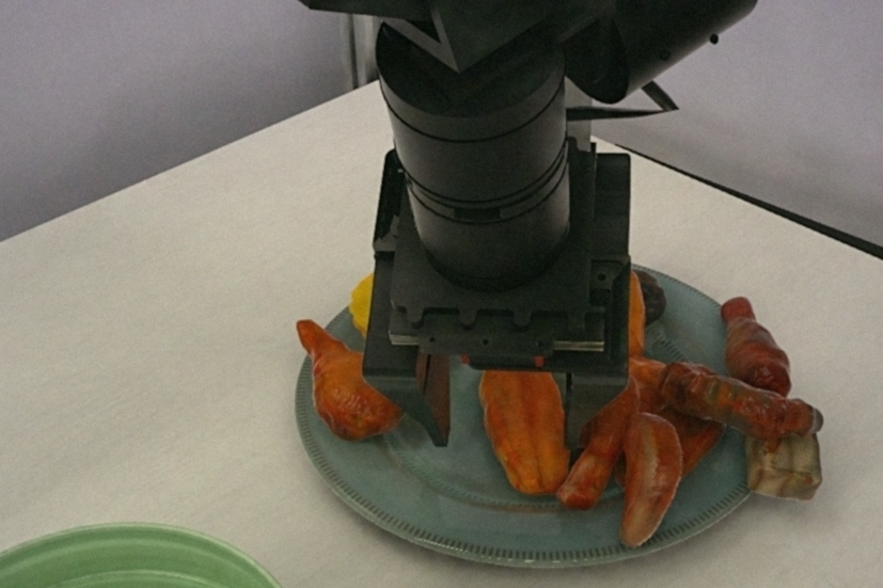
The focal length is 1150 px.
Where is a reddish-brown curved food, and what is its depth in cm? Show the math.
Location: (656, 451)
Edges: (649, 536), (652, 415)
Size in the image = sqrt((652 - 649)^2 + (536 - 415)^2) = 121 px
Actual size ≈ 5.0 cm
Distance from the camera = focal length * actual size / size in the image = 1150 * 5.0 / 121 = 47.5 cm
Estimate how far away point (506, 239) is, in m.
0.396
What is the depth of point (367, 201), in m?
0.718
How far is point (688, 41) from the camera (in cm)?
36.5
